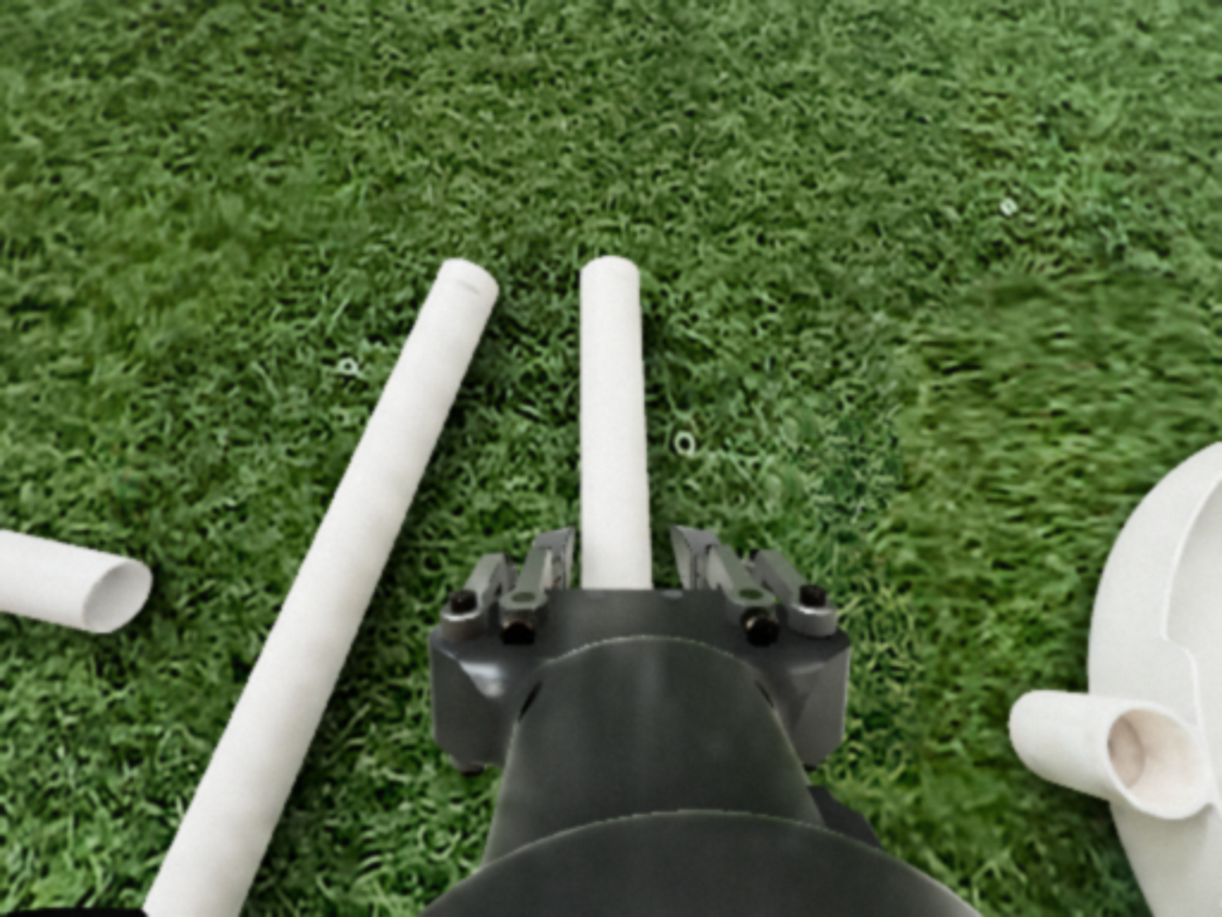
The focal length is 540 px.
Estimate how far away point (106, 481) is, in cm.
25.2
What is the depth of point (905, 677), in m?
0.232
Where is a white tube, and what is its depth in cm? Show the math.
Position in the image: (605, 469)
Edges: (582, 423), (644, 422)
Size in the image = sqrt((644 - 582)**2 + (423 - 422)**2) = 62 px
Actual size ~ 2.7 cm
Depth = focal length * actual size / size in the image = 540 * 2.7 / 62 = 23.5 cm
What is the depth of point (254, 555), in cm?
24.3
